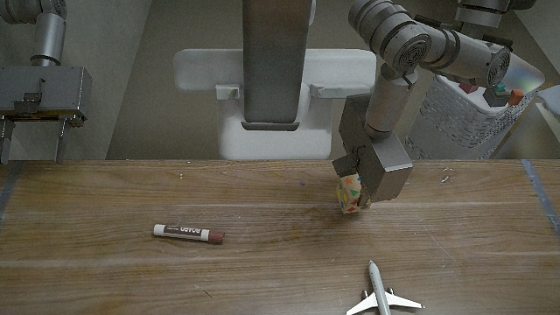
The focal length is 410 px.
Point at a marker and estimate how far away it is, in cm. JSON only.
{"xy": [204, 235], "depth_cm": 71.6}
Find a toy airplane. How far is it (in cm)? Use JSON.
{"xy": [377, 301], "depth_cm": 66.2}
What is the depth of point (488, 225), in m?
0.783
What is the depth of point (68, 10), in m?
1.502
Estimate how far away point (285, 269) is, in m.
0.706
